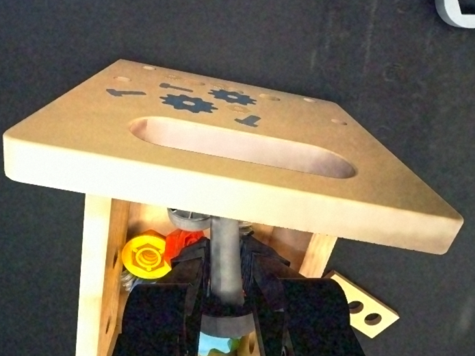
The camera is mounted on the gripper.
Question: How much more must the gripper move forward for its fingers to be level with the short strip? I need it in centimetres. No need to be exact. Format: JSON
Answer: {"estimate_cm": 7}

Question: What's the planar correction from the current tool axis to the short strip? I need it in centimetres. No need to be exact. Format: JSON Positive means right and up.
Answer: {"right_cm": 12, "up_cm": -11}

